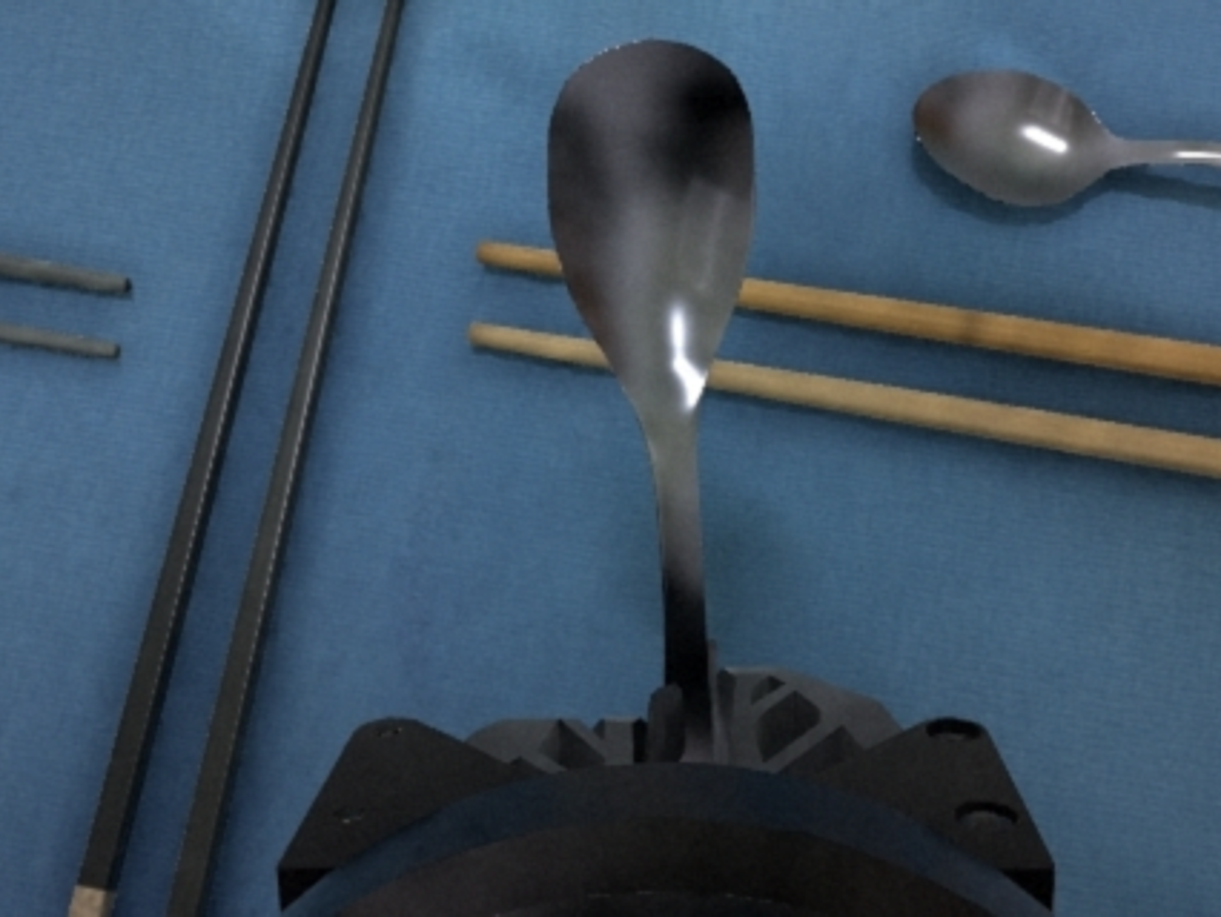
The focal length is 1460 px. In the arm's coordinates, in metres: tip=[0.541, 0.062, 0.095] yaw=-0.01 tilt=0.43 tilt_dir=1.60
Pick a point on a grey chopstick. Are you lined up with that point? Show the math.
Grey chopstick: at (67, 273)
Where the gripper would land: (694, 701)
Gap right in the picture ≈ -0.125 m
Gap up in the picture ≈ 0.084 m
Picture right, in the arm's axes = (cos(yaw), sin(yaw)) = (cos(-0.01), sin(-0.01)) = (1.000, -0.010)
Picture up, in the arm's axes = (-sin(yaw), cos(yaw)) = (0.010, 1.000)
Move = gap right · picture right + gap up · picture up = -0.125 · (1.000, -0.010) + 0.084 · (0.010, 1.000) = (-0.124, 0.085) m
Goal = tip + move = (0.541, 0.062) + (-0.124, 0.085) = (0.417, 0.147) m
Distance to move = √((-0.124)² + 0.085²) = 0.150 m
Lined up (within 0.02 m)? 0.150 ≥ 0.02, so no
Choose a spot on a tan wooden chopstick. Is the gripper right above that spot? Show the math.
Tan wooden chopstick: at (996, 333)
Where the gripper would land: (694, 701)
Gap right in the picture ≈ 0.059 m
Gap up in the picture ≈ 0.070 m
Picture right, in the arm's axes = (cos(yaw), sin(yaw)) = (cos(-0.01), sin(-0.01)) = (1.000, -0.010)
Picture up, in the arm's axes = (-sin(yaw), cos(yaw)) = (0.010, 1.000)
Move = gap right · picture right + gap up · picture up = 0.059 · (1.000, -0.010) + 0.070 · (0.010, 1.000) = (0.060, 0.069) m
Goal = tip + move = (0.541, 0.062) + (0.060, 0.069) = (0.601, 0.131) m
Distance to move = √(0.060² + 0.069²) = 0.091 m
Lined up (within 0.02 m)? 0.091 ≥ 0.02, so no
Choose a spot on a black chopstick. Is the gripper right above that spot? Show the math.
Black chopstick: at (210, 789)
Where the gripper would land: (694, 701)
Gap right in the picture ≈ -0.088 m
Gap up in the picture ≈ -0.017 m
Picture right, in the arm's axes = (cos(yaw), sin(yaw)) = (cos(-0.01), sin(-0.01)) = (1.000, -0.010)
Picture up, in the arm's axes = (-sin(yaw), cos(yaw)) = (0.010, 1.000)
Move = gap right · picture right + gap up · picture up = -0.088 · (1.000, -0.010) + (-0.017) · (0.010, 1.000) = (-0.088, -0.016) m
Goal = tip + move = (0.541, 0.062) + (-0.088, -0.016) = (0.453, 0.046) m
Distance to move = √((-0.088)² + (-0.016)²) = 0.089 m
Lined up (within 0.02 m)? 0.089 ≥ 0.02, so no
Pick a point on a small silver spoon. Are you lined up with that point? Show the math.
Small silver spoon: at (978, 133)
Where the gripper would land: (694, 701)
Gap right in the picture ≈ 0.058 m
Gap up in the picture ≈ 0.114 m
Picture right, in the arm's axes = (cos(yaw), sin(yaw)) = (cos(-0.01), sin(-0.01)) = (1.000, -0.010)
Picture up, in the arm's axes = (-sin(yaw), cos(yaw)) = (0.010, 1.000)
Move = gap right · picture right + gap up · picture up = 0.058 · (1.000, -0.010) + 0.114 · (0.010, 1.000) = (0.059, 0.113) m
Goal = tip + move = (0.541, 0.062) + (0.059, 0.113) = (0.600, 0.175) m
Distance to move = √(0.059² + 0.113²) = 0.127 m
Lined up (within 0.02 m)? 0.127 ≥ 0.02, so no
